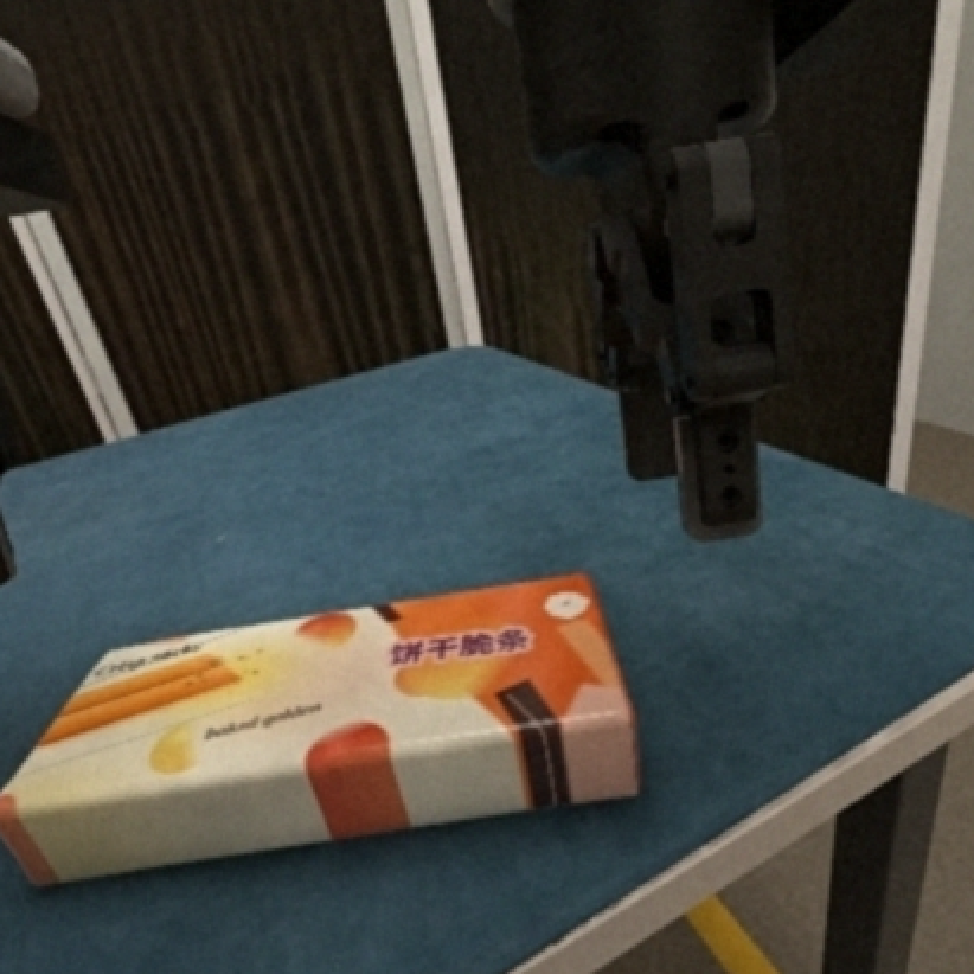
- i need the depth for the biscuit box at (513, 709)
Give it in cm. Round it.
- 24 cm.
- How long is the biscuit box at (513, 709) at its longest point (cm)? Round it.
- 22 cm.
